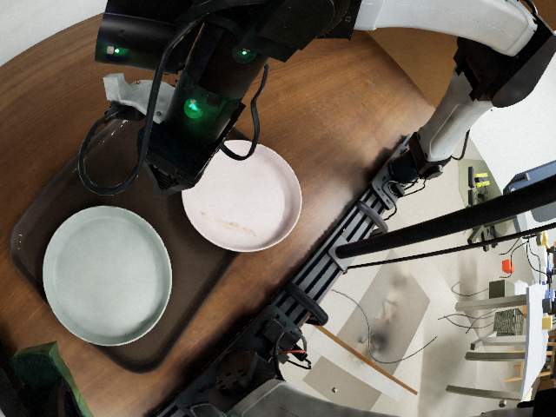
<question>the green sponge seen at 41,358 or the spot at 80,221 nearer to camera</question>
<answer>the green sponge seen at 41,358</answer>
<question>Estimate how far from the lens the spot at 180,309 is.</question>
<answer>0.328 m</answer>
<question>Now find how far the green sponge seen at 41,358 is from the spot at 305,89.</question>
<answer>0.649 m</answer>
